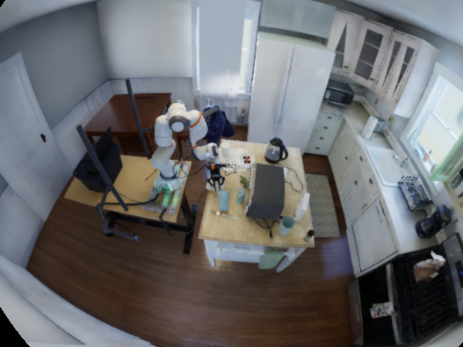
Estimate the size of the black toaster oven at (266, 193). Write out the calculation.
Real span ≈ 38.8 cm
Edge pixels: (263, 218), (270, 165)
Span in pixels = √((270 − 263)² + (218 − 165)²) = 53 px
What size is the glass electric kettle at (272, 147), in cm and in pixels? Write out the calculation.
Real span ≈ 20.5 cm
Edge pixels: (268, 139), (279, 160)
Span in pixels = √((279 − 268)² + (160 − 139)²) = 24 px
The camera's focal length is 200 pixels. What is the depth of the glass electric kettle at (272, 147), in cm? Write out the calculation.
Distance = focal length × real span ÷ span in pixels = 200 × 20.5 ÷ 24 = 170.8 cm
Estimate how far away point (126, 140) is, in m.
2.326
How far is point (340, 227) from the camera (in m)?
2.288
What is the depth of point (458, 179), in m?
0.906
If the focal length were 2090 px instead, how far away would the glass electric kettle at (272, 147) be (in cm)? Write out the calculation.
Distance = focal length × real span ÷ span in pixels = 2090 × 20.5 ÷ 24 = 1785.2 cm
